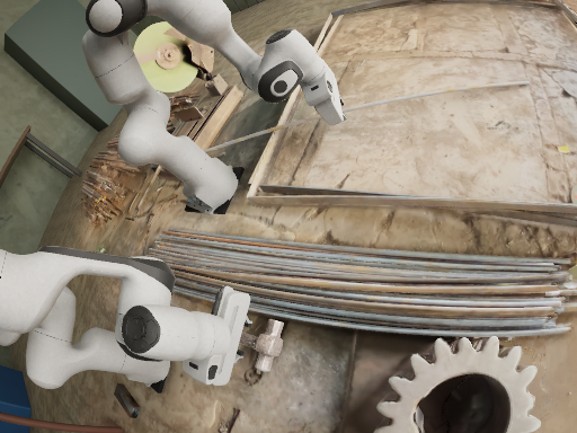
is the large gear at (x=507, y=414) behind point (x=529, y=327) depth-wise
no

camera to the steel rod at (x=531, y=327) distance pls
around 307 millimetres

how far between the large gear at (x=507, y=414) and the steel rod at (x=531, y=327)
around 170 millimetres

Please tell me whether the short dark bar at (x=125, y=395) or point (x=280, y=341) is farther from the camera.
the short dark bar at (x=125, y=395)

